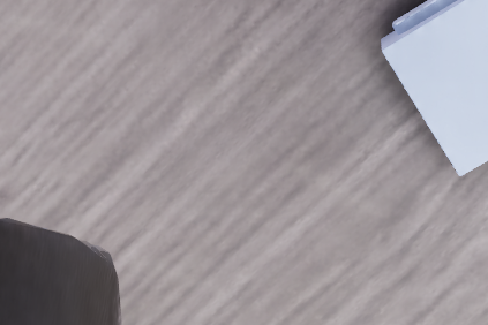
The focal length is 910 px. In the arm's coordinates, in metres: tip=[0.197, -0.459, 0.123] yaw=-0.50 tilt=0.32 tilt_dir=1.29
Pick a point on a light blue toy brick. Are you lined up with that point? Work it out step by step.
Light blue toy brick: at (447, 80)
Spot straight below the gripper: (358, 70)
Offset right in the image ≈ 0.014 m
Offset up in the image ≈ 0.001 m
Image right, in the arm's axes = (cos(yaw), sin(yaw)) = (cos(-0.50), sin(-0.50)) = (0.878, -0.479)
Image up, in the arm's axes = (-sin(yaw), cos(yaw)) = (0.479, 0.878)
Move = offset right × image right + offset up × image up = 0.014 × (0.878, -0.479) + 0.001 × (0.479, 0.878) = (0.013, -0.006) m
Target = tip + move = (0.197, -0.459) + (0.013, -0.006) = (0.210, -0.465) m
Distance to move = √(0.013² + (-0.006)²) = 0.014 m
Lined up (within 0.02 m)? 0.014 < 0.02, so yes
